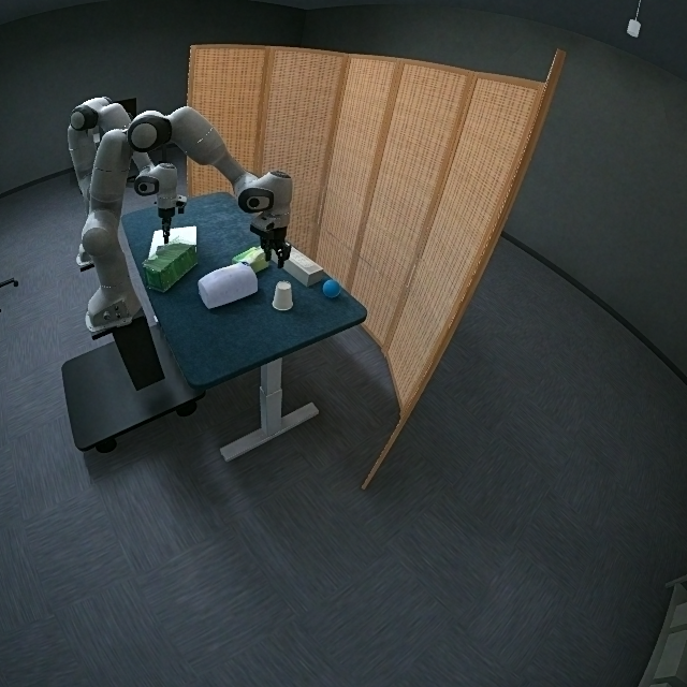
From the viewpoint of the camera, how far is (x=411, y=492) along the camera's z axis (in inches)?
60.98

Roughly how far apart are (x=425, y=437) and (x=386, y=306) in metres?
0.811

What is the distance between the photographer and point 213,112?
1673 millimetres

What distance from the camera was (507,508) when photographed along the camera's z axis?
5.014ft

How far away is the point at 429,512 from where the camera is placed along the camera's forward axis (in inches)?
58.24

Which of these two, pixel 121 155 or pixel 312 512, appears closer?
pixel 121 155

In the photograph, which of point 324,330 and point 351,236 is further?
point 351,236

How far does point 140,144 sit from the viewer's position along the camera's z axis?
0.630 meters

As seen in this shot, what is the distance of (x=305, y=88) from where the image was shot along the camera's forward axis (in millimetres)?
1711

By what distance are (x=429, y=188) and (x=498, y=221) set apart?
1020mm

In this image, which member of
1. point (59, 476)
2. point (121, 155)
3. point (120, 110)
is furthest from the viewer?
point (59, 476)

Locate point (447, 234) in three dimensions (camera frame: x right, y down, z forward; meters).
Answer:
(0.456, -0.480, 1.389)

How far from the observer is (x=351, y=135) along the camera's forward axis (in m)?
1.808

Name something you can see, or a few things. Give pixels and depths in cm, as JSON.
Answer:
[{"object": "lavender tissue pack", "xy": [225, 287], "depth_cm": 109.9}, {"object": "clear plastic box", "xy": [175, 252], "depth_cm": 117.3}, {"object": "long grey white box", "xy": [296, 264], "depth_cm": 130.5}]

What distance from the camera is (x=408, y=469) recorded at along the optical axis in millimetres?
1639

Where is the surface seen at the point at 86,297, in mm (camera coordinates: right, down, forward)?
(-2007, -356, 2094)

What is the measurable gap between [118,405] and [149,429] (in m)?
0.233

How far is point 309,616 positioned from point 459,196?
72.59 inches
